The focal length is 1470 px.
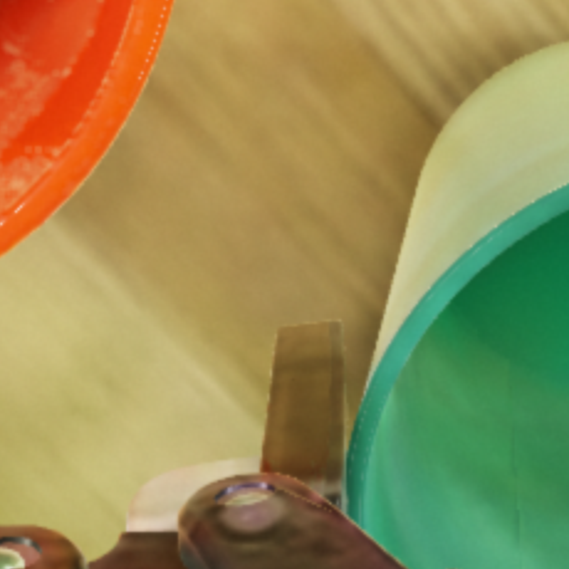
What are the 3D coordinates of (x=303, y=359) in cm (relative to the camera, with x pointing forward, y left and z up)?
(15.0, -0.2, -0.8)

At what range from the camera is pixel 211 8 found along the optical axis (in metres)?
0.208

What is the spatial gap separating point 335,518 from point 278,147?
108 mm

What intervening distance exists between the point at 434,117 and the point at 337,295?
0.104 ft

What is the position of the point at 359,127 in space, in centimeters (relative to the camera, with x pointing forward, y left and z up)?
(21.4, -1.1, 2.3)

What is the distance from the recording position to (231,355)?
229 millimetres

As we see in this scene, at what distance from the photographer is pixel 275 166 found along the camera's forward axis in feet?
0.711

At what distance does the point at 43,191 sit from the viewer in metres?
0.163

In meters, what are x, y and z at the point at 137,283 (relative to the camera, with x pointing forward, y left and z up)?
(0.225, 0.022, 0.000)

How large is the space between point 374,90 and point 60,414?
0.235 ft

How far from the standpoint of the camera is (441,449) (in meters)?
0.186

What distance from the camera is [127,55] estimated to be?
0.156 m

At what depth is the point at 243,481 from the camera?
4.83 inches

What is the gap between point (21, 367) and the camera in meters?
0.231

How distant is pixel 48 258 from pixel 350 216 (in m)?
0.046

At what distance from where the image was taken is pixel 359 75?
8.30 inches

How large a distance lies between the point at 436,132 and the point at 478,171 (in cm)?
5.8

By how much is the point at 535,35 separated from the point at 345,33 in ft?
0.090
